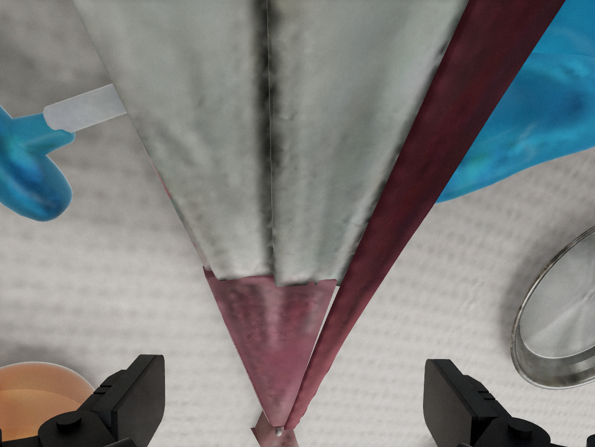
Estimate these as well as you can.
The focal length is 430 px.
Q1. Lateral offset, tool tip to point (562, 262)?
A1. right by 6.6 in

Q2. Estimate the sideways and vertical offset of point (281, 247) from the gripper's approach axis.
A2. left by 0.2 in, up by 1.6 in

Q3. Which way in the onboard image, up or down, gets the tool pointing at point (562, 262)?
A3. up

